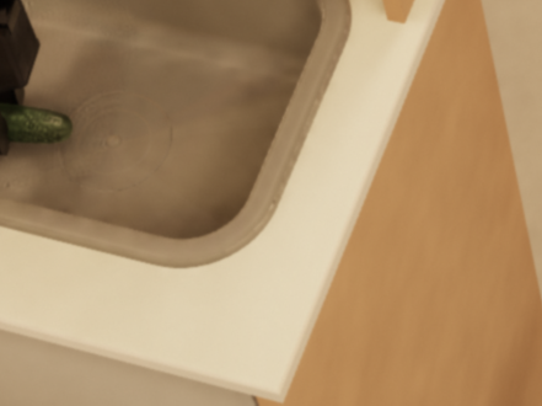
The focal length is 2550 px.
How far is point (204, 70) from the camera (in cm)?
131.3
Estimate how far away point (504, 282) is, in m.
1.486
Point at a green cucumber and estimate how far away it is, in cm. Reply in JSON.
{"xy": [36, 127], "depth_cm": 128.8}
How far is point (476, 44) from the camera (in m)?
1.330
